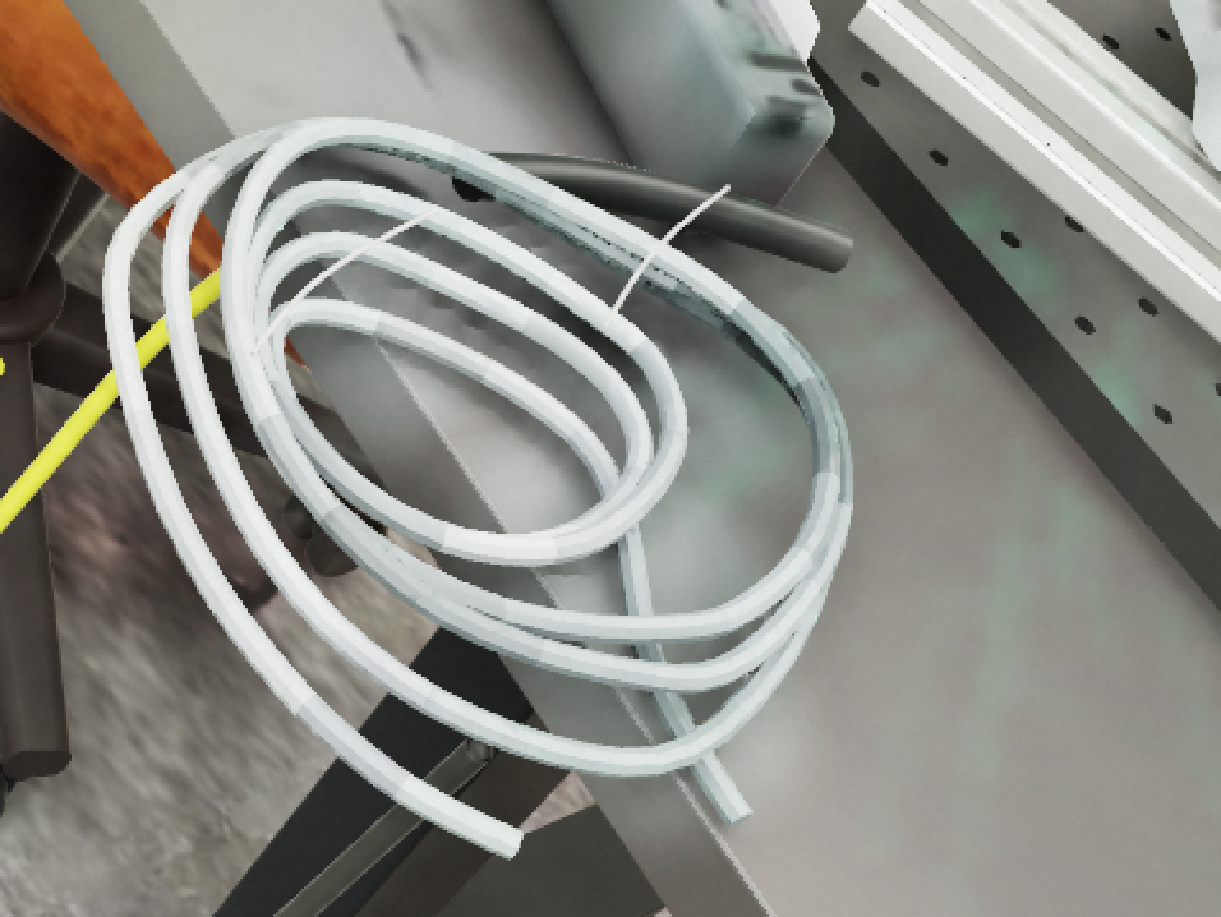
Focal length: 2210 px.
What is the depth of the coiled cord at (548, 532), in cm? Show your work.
True span ≈ 13.1 cm
Edges: (104, 311), (796, 656)
Span in the image = √((796 − 104)² + (656 − 311)²) = 773 px
Depth = focal length × true span / span in the image = 2210 × 13.1 / 773 = 37.5 cm
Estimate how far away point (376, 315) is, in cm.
39.7
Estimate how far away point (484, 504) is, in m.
0.387
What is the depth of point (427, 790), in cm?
33.9
